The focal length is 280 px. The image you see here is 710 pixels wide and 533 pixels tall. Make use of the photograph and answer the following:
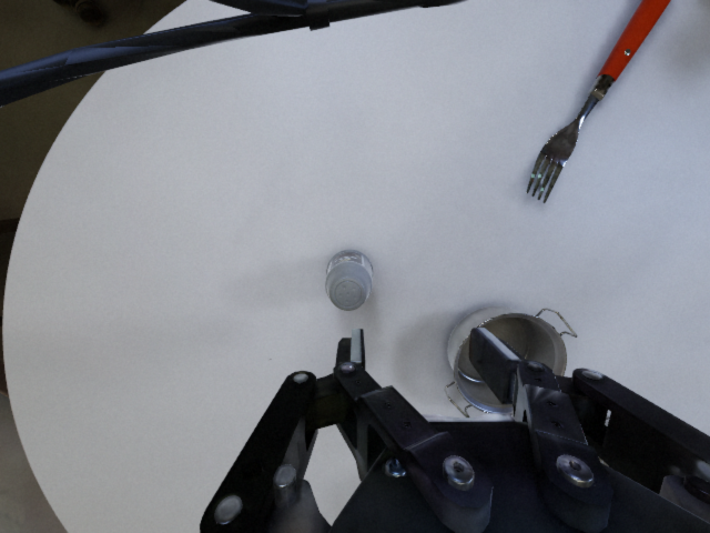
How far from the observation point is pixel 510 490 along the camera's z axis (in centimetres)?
6.5

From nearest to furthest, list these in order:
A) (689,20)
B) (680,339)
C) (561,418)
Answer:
(561,418), (689,20), (680,339)

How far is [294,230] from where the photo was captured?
10.38 inches

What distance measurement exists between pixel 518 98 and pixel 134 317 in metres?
0.42

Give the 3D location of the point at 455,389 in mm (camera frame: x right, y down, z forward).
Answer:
(108, 131, 299)

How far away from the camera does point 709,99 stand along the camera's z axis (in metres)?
0.24

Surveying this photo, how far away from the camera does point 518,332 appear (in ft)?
0.93

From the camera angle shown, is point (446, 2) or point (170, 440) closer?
point (446, 2)

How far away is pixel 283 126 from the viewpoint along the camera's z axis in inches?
9.63

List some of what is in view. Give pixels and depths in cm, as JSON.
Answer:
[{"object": "grey shaker", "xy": [350, 273], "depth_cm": 20.3}, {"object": "fork", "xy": [648, 18], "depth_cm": 21.5}]

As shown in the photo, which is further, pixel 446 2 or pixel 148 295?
pixel 148 295

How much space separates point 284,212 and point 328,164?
2.36 inches

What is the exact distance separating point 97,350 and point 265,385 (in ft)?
0.58

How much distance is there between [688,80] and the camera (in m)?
0.24

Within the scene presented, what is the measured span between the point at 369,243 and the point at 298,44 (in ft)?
0.58

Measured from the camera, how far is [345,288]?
20.1cm

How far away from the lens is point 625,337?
0.28m

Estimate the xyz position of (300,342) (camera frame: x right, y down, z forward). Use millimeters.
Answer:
(-56, 78, 288)
